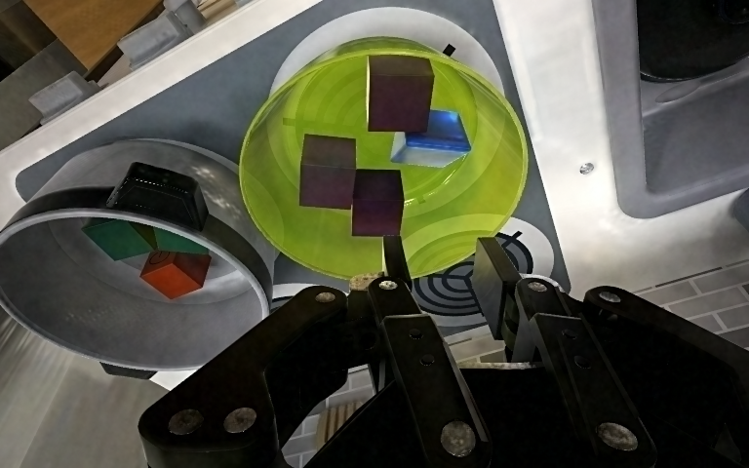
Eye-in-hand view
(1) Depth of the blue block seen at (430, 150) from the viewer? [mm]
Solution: 190 mm
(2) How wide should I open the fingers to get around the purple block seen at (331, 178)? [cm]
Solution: 2.5 cm
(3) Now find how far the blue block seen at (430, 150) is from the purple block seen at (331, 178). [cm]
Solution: 4.7 cm
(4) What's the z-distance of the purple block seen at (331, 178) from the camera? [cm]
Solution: 20.2 cm
